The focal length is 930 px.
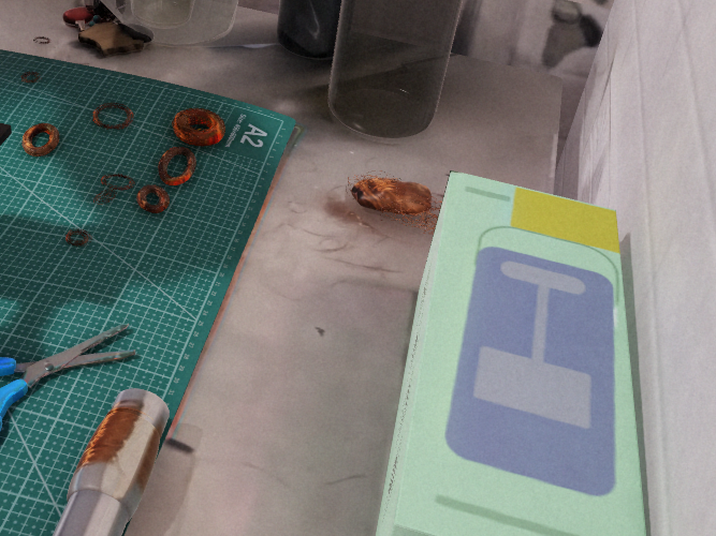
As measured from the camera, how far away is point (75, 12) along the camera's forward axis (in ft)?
2.982

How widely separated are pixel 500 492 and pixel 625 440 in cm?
7.5

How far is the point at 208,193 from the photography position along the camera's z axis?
71.8cm

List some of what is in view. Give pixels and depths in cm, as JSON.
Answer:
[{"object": "mint green cardboard box", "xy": [560, 532], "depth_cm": 40.6}, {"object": "small clutter", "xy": [116, 43], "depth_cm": 87.9}, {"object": "tall dark bottle", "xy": [406, 77], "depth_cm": 78.4}]

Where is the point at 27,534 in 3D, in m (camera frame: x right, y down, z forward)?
(-0.172, 0.139, 0.479)

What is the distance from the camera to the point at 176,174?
727 millimetres

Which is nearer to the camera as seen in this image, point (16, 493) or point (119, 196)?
point (16, 493)

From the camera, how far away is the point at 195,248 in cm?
66.7

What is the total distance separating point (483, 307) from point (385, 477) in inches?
4.61

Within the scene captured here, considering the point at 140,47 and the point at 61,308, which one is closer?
the point at 61,308

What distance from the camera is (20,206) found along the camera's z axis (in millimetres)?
672

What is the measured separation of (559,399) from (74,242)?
35.7cm

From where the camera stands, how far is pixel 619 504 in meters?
0.423

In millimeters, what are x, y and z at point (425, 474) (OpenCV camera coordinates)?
(29, 91, 417)

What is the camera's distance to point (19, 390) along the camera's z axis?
1.754 feet

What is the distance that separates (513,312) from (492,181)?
4.86 inches

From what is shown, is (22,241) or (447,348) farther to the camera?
(22,241)

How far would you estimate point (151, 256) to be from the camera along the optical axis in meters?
0.649
